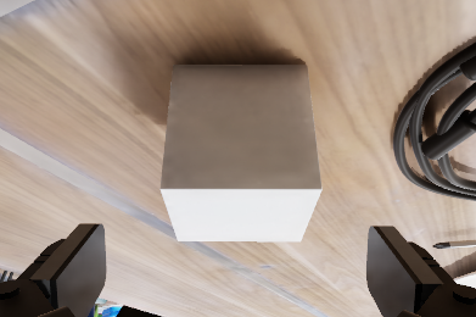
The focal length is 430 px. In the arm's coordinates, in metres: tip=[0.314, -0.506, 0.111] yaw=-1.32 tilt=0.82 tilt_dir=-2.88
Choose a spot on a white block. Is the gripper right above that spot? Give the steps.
White block: pixel (261, 135)
Spot straight below the gripper: (235, 46)
Gap right in the image ≈ 0.011 m
Gap up in the image ≈ -0.011 m
Image right, in the arm's axes = (cos(yaw), sin(yaw)) = (cos(-1.32), sin(-1.32)) = (0.248, -0.969)
Image up, in the arm's axes = (-sin(yaw), cos(yaw)) = (0.969, 0.248)
Move = gap right × image right + gap up × image up = 0.011 × (0.248, -0.969) + (-0.011) × (0.969, 0.248) = (-0.008, -0.013) m
New position = tip + move = (0.314, -0.506) + (-0.008, -0.013) = (0.306, -0.519) m
Distance to move = √((-0.008)² + (-0.013)²) = 0.015 m
Lined up (within 0.02 m)? 0.015 < 0.02, so yes
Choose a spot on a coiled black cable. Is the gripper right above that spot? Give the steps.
Coiled black cable: pixel (459, 126)
Spot straight below the gripper: (235, 46)
Gap right in the image ≈ 0.111 m
Gap up in the image ≈ -0.037 m
Image right, in the arm's axes = (cos(yaw), sin(yaw)) = (cos(-1.32), sin(-1.32)) = (0.248, -0.969)
Image up, in the arm's axes = (-sin(yaw), cos(yaw)) = (0.969, 0.248)
Move = gap right × image right + gap up × image up = 0.111 × (0.248, -0.969) + (-0.037) × (0.969, 0.248) = (-0.008, -0.117) m
New position = tip + move = (0.314, -0.506) + (-0.008, -0.117) = (0.306, -0.623) m
Distance to move = √((-0.008)² + (-0.117)²) = 0.117 m
Lined up (within 0.02 m)? 0.117 ≥ 0.02, so no
